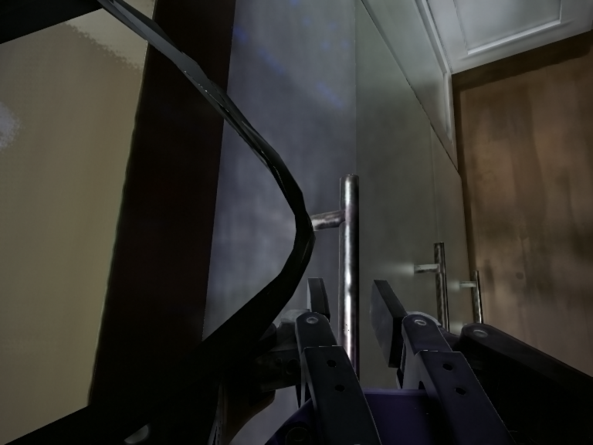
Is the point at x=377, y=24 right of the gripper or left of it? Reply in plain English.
Relative to my fingers, the point at x=377, y=24 is on my right.
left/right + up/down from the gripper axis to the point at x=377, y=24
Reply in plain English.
The alignment correction needed for the point at x=377, y=24 in the gripper frame is 7.0 cm to the right and 20.1 cm up.
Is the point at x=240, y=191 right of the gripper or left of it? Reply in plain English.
Relative to my fingers, the point at x=240, y=191 is on my left.
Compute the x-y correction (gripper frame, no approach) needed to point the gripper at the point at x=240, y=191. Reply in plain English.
To line the gripper up with the point at x=240, y=191 in its own frame, it should move 5.1 cm to the left and 4.9 cm up.
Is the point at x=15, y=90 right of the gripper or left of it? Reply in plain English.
Relative to my fingers, the point at x=15, y=90 is on my left.
